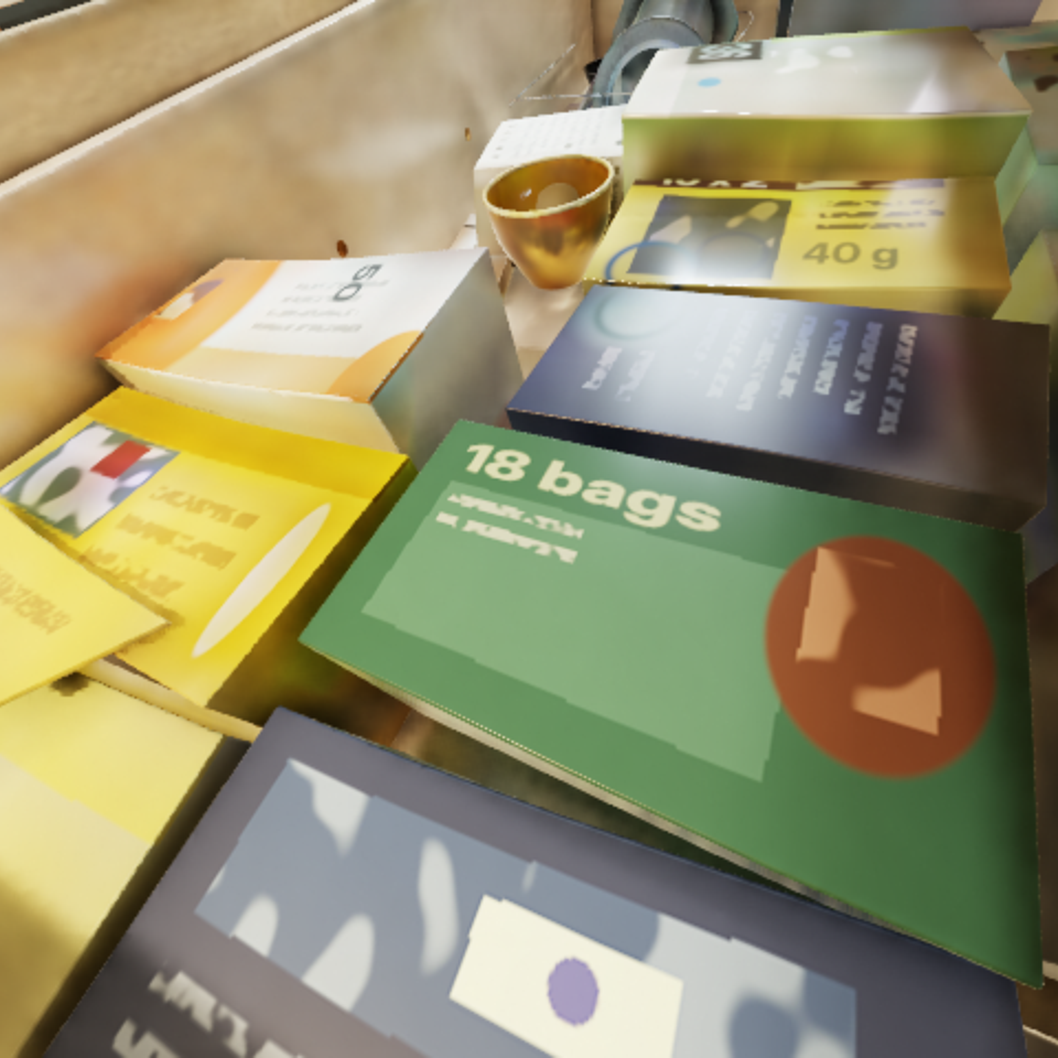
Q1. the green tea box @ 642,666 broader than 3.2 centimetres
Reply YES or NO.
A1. YES

